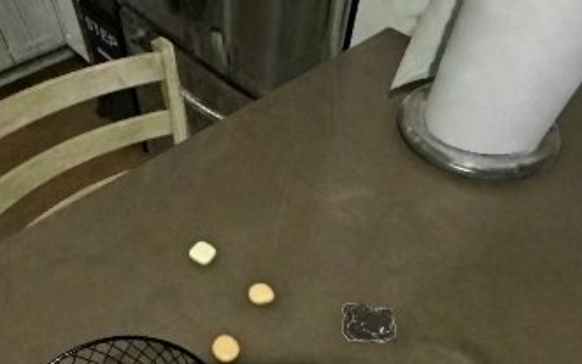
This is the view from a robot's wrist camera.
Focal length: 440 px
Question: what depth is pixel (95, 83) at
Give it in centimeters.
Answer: ~67.0cm.

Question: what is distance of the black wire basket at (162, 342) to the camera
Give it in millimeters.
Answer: ~266mm.

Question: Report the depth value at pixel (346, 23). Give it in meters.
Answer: ~0.857m.

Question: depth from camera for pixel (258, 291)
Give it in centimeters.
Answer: ~41.2cm.

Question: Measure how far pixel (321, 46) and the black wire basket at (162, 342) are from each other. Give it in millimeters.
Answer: ~690mm.

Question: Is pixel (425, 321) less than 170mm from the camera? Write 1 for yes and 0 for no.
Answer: 0

